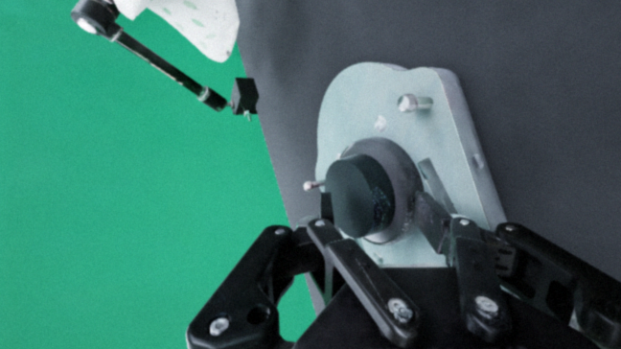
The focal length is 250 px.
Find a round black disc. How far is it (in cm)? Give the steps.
Position in the image: (386, 217)
Edges: (359, 140), (391, 244)
Apparent size = √((391 - 359)² + (244 - 140)²) = 109 px
Actual size ≈ 8.3 cm
Distance = focal length × actual size / apparent size = 250 × 8.3 / 109 = 19.0 cm
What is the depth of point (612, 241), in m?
0.120
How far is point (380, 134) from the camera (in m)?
0.205
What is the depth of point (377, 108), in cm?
20.5
